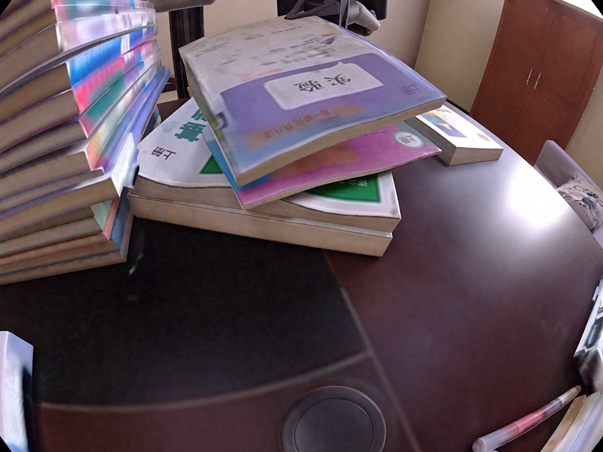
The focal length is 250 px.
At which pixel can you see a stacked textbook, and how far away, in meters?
(111, 25), 0.098 meters

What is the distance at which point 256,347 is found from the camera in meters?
0.132

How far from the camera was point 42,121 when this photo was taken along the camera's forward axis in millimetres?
71

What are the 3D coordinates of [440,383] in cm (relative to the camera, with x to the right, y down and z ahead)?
(8.6, 9.7, 11.9)

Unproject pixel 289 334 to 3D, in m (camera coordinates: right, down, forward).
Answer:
(-0.007, 0.064, 0.139)

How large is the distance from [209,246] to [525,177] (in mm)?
493

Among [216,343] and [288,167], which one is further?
[288,167]

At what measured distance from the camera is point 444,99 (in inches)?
6.75

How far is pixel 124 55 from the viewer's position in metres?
0.133

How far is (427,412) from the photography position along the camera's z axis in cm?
10.7

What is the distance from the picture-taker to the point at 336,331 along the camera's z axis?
0.467ft

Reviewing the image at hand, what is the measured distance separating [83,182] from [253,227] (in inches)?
4.63

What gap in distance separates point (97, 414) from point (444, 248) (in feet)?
0.925

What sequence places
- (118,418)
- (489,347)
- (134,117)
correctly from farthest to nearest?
(134,117) → (489,347) → (118,418)

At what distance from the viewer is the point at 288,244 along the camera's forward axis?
18.5cm

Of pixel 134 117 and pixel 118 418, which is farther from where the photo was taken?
pixel 134 117

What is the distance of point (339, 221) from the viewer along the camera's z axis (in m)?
0.165

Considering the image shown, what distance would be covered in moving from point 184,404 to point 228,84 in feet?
0.734
